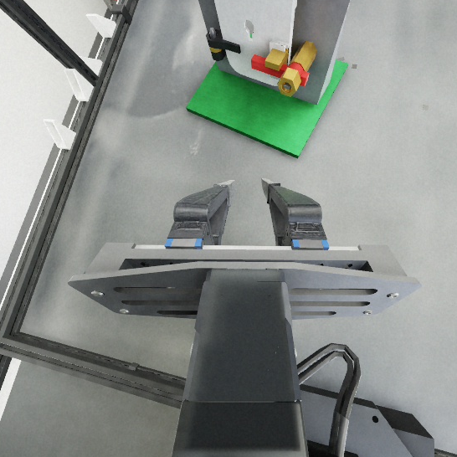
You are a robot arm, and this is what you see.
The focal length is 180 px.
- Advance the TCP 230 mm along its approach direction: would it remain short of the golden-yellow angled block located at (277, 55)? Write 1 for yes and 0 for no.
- 0
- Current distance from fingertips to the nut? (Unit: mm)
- 129 mm.
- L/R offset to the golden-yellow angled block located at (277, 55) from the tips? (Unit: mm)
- Right by 30 mm.
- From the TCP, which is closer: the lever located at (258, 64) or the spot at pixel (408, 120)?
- The lever located at (258, 64).
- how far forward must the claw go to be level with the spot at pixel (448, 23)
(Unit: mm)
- 269 mm.
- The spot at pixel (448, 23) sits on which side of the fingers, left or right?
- Right.
